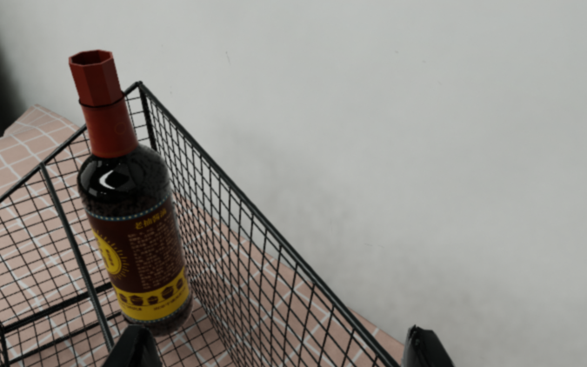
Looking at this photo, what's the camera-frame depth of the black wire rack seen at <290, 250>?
0.188 meters

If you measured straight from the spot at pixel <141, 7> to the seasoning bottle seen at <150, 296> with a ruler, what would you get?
0.294 meters

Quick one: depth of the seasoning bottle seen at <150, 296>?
0.330 meters

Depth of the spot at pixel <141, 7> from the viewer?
0.435 meters

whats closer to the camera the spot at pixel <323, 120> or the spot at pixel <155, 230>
the spot at pixel <155, 230>

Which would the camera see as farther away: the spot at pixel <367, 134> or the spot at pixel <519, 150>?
the spot at pixel <367, 134>

